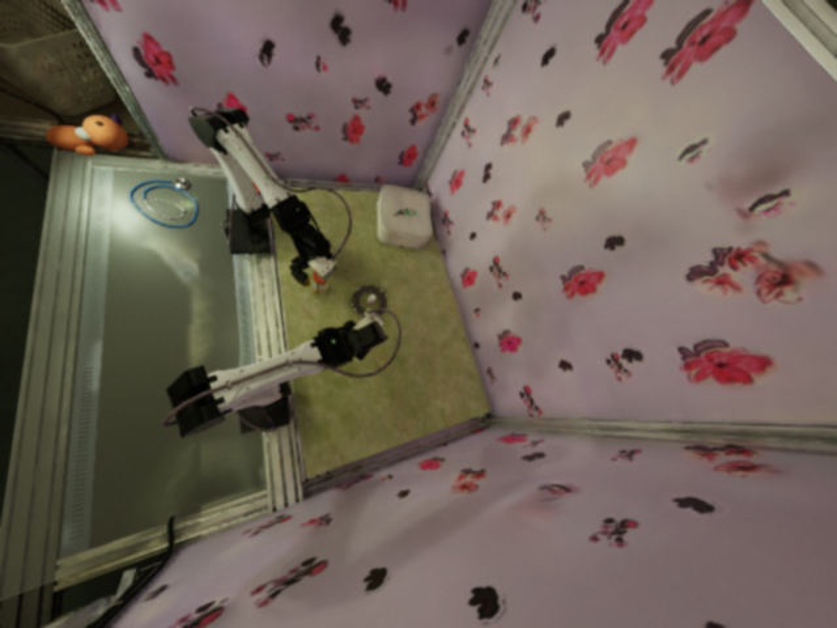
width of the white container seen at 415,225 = 24.5 centimeters
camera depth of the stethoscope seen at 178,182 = 92.5 centimeters
